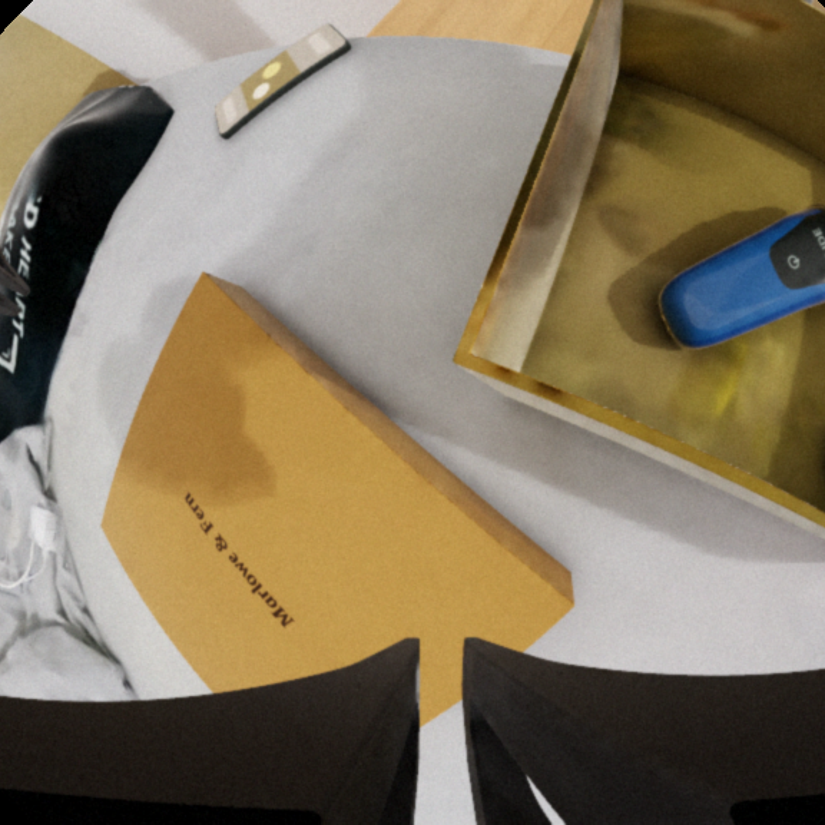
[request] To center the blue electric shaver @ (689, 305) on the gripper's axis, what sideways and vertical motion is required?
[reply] 11.6 centimeters to the right; 10.5 centimeters up.
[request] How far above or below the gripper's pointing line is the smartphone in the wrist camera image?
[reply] 39.7 centimeters up.
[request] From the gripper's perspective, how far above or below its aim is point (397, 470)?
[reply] 3.4 centimeters up.
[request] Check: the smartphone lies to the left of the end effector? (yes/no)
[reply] Yes.
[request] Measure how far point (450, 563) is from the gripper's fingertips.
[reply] Approximately 9.8 centimeters.
